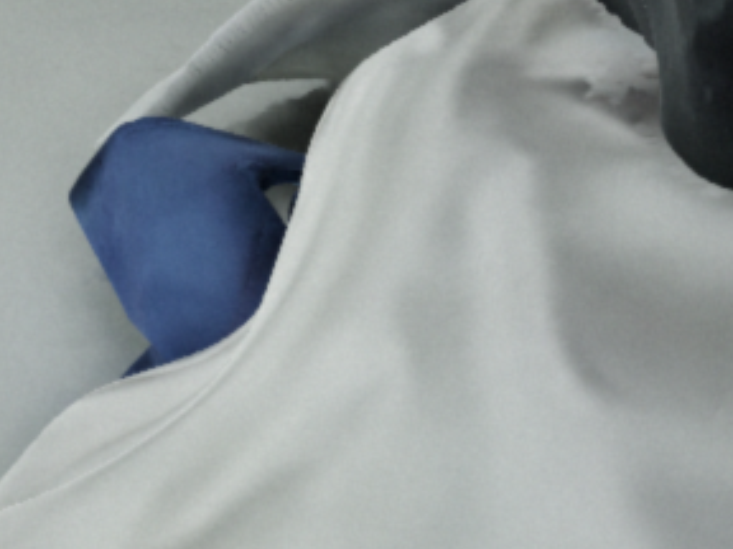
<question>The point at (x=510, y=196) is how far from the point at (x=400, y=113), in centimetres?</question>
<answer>2.1 centimeters.</answer>
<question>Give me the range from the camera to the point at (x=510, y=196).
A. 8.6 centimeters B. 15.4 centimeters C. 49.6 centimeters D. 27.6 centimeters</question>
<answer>A</answer>
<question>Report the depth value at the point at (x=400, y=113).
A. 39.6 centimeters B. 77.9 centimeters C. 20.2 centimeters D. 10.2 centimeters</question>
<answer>D</answer>
